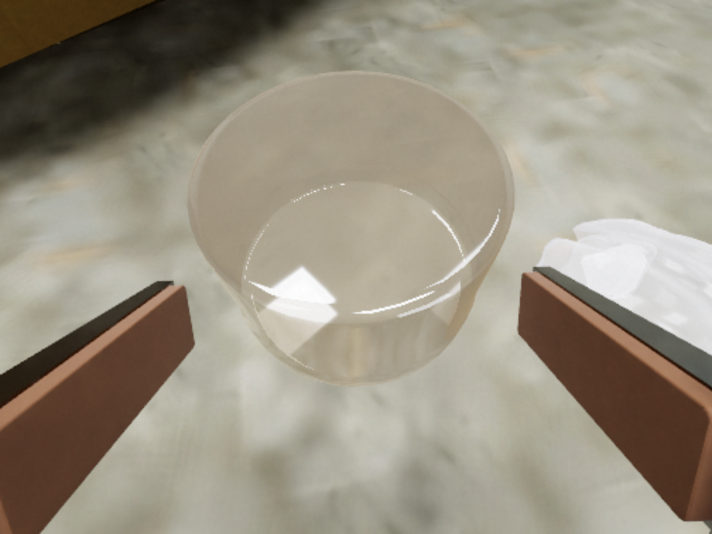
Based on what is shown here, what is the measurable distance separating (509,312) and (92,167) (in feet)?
0.681

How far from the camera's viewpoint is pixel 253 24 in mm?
247

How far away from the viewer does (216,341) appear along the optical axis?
0.475 feet

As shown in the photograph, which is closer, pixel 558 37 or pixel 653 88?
pixel 653 88

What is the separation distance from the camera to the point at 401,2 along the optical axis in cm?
25.7

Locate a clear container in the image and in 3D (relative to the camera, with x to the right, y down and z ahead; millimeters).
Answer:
[365,239], at (3, -7, 91)

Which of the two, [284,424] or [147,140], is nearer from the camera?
[284,424]

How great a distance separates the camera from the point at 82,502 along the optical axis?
0.122 meters

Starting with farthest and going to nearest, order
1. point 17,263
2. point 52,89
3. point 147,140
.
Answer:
point 52,89
point 147,140
point 17,263

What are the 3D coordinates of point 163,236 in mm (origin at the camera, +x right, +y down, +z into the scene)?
(-85, -14, 168)

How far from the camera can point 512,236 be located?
16.2 cm

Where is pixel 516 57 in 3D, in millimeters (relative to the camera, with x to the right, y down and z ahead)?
(101, -132, 224)

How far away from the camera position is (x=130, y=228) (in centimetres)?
17.1

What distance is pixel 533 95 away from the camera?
0.207 meters

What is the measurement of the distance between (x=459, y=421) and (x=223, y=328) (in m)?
0.093

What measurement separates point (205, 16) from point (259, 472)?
0.281m

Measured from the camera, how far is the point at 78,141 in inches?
7.78

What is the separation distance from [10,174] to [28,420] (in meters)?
0.205
